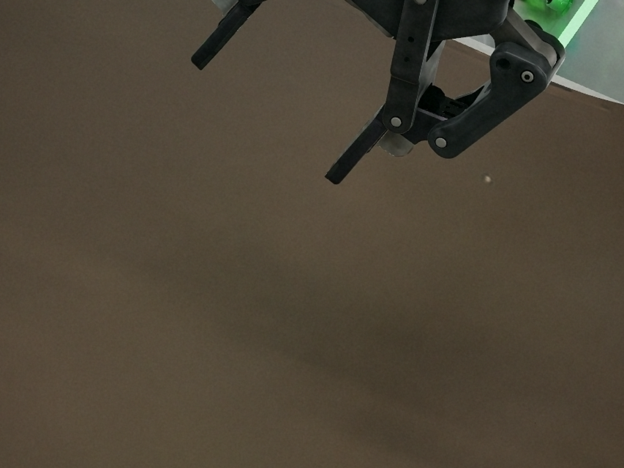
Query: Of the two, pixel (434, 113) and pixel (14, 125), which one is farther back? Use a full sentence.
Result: As for pixel (434, 113) and pixel (14, 125), the farther away is pixel (14, 125).
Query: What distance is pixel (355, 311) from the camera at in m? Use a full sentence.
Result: The camera sees pixel (355, 311) at a depth of 1.39 m.
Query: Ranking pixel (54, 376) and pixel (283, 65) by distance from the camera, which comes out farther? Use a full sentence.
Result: Of pixel (54, 376) and pixel (283, 65), the more remote from the camera is pixel (283, 65).
